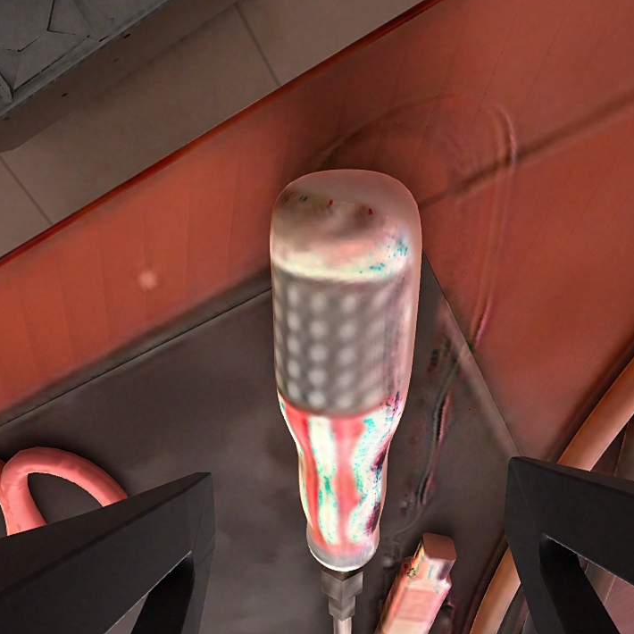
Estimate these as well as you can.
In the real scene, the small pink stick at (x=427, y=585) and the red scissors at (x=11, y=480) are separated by 14.1 cm, point to point.
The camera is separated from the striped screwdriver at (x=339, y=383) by 11.4 cm.
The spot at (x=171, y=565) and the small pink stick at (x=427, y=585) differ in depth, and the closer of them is the spot at (x=171, y=565).
